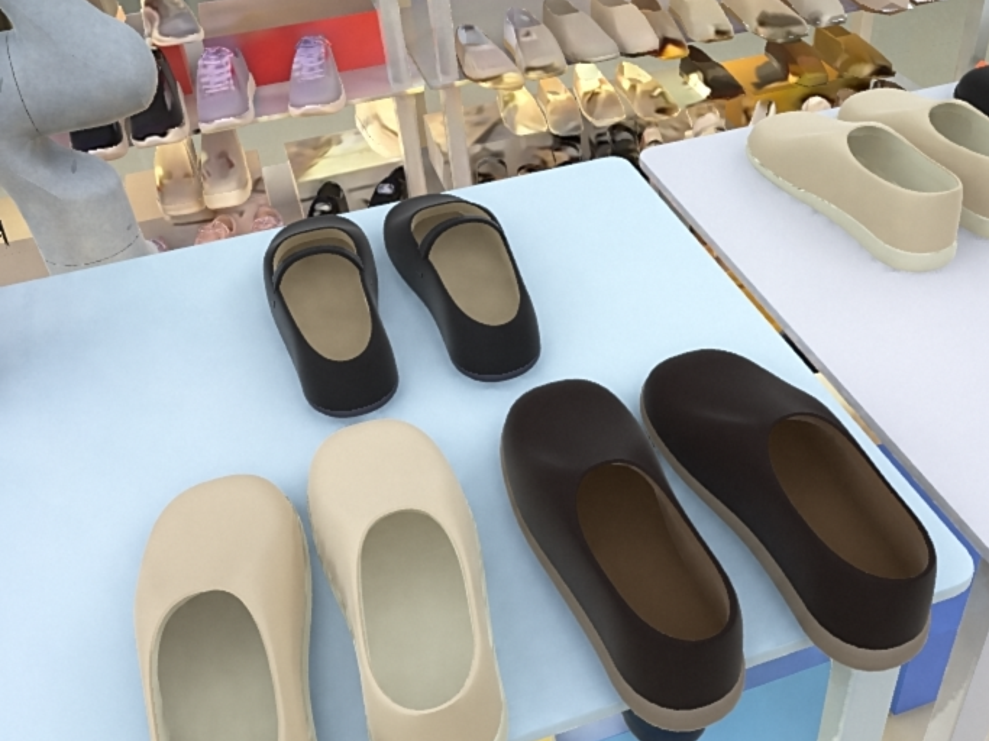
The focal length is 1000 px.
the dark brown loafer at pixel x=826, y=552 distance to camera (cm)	45.6
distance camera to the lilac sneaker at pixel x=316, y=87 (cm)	173.3
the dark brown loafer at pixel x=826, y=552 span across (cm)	7.9
